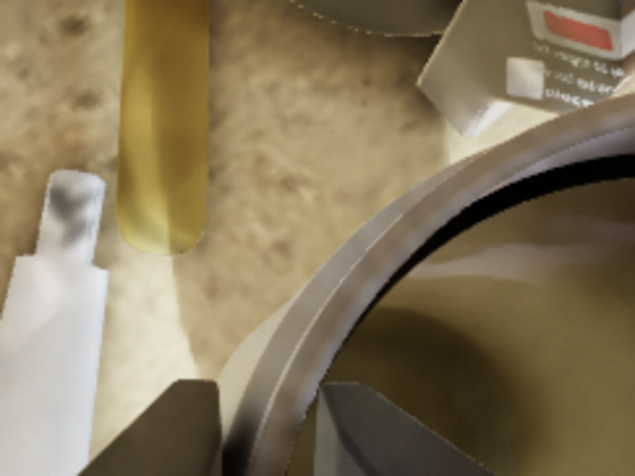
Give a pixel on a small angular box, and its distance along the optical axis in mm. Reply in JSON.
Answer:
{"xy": [550, 14], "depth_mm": 256}

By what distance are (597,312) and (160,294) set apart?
165 millimetres

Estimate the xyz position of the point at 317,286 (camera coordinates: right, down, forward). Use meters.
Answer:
(0.000, 0.004, 0.103)

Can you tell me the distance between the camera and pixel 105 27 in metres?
0.342

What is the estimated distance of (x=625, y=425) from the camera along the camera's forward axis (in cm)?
20.6

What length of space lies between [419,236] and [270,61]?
0.262 m

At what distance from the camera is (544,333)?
0.216m

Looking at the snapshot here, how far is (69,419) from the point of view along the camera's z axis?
31.4 cm

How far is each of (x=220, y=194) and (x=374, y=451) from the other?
9.79 inches

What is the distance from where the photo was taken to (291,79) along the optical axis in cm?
34.5

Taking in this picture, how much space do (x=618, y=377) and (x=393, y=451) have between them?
0.118 metres

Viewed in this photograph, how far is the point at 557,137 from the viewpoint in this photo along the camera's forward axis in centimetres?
9.0

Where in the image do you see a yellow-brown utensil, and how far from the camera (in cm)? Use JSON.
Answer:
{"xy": [152, 48], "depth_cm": 33.6}

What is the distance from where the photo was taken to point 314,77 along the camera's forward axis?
0.345 meters

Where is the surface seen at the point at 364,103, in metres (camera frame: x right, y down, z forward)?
(0.013, -0.038, 0.345)

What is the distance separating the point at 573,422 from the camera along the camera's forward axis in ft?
0.753
